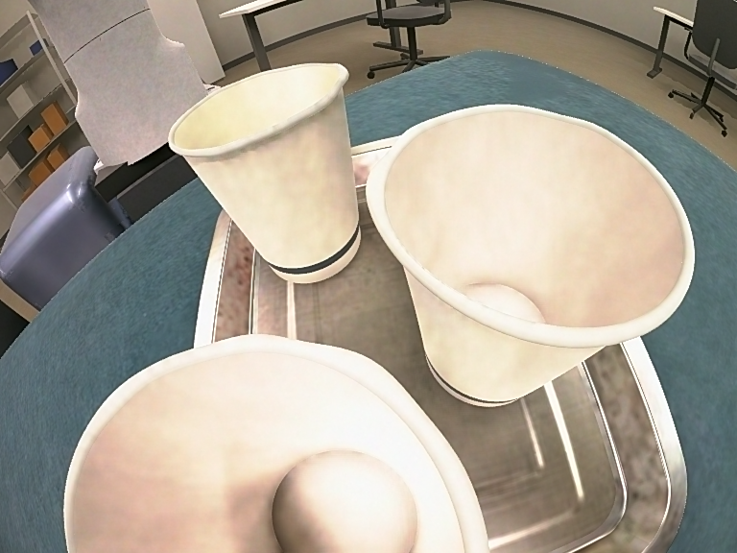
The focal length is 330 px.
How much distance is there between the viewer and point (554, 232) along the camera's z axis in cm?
10.3

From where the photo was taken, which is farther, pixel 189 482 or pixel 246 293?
pixel 246 293

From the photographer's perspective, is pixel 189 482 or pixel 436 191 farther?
pixel 436 191

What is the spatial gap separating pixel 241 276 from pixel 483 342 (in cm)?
13.9

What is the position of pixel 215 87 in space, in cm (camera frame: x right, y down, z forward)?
(-18.7, -23.1, 32.2)

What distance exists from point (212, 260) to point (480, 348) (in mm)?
149

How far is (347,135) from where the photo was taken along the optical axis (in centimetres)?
12.2

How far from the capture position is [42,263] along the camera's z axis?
27.9cm

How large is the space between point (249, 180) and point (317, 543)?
0.426 feet

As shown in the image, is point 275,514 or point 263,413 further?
point 275,514

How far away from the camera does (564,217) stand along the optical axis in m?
0.096

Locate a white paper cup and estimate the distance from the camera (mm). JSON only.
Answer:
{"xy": [466, 196], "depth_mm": 103}

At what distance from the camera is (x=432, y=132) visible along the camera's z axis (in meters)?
0.081

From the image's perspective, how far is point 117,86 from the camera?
210mm

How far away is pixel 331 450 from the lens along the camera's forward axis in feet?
0.358

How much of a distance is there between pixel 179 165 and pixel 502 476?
0.377 metres

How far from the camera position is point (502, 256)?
126 mm

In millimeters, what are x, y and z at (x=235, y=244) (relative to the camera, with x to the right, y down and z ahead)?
(-75, -18, 173)
